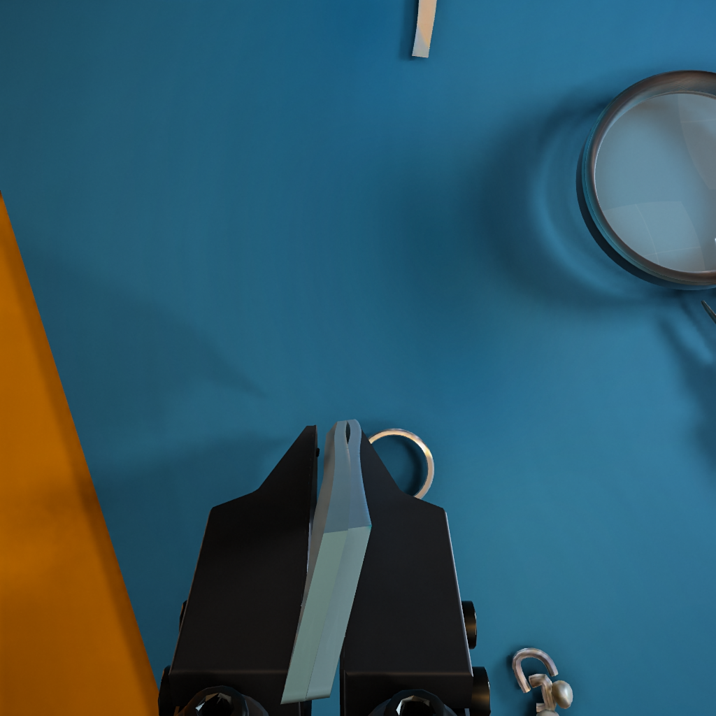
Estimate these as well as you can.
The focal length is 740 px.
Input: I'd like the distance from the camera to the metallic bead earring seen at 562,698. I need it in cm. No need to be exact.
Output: roughly 16 centimeters
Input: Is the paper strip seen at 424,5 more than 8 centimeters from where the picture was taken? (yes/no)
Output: yes
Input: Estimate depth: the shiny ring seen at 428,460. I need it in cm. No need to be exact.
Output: roughly 17 centimeters
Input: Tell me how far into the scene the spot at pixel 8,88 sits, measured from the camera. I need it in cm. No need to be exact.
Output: roughly 19 centimeters
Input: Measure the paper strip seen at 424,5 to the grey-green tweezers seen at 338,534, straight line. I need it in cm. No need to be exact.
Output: roughly 18 centimeters
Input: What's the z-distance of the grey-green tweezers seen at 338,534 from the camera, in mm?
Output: roughly 36 millimeters
